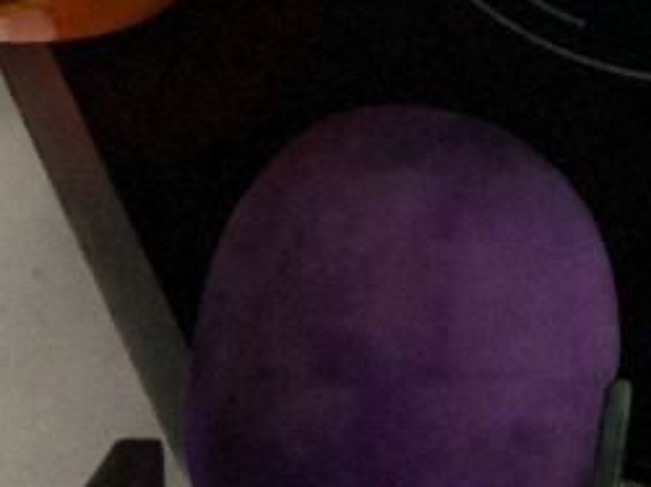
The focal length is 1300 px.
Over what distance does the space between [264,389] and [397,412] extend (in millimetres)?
21

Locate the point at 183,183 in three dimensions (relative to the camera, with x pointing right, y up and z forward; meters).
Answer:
(-0.027, 0.011, 0.248)

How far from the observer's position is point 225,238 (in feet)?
0.690

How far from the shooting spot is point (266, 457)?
0.188 metres

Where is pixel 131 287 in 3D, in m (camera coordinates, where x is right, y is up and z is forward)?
(-0.036, -0.008, 0.249)

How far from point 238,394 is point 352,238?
0.029 metres

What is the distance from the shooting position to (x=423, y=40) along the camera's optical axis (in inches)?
9.65

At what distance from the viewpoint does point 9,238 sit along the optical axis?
0.839ft

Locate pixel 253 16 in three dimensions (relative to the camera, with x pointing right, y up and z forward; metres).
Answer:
(-0.014, 0.043, 0.248)

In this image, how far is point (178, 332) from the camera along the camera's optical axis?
0.813ft

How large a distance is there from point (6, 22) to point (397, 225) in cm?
6.0

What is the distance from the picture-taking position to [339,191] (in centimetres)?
19.2

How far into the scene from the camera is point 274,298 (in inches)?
7.52

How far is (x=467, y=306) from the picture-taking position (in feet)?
0.596

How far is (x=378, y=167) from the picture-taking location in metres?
0.191
